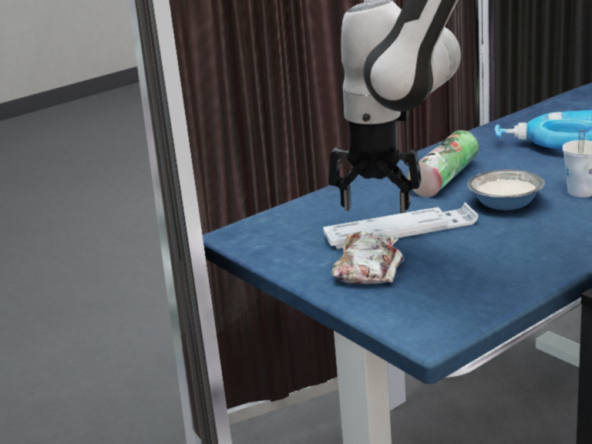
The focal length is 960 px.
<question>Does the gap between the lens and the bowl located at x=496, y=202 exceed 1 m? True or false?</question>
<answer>true</answer>
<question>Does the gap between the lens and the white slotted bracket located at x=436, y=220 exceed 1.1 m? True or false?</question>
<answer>true</answer>
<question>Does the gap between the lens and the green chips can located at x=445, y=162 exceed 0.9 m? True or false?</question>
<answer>true</answer>
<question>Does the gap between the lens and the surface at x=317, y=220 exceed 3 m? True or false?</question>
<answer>false</answer>
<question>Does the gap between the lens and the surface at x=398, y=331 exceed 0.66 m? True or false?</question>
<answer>true</answer>
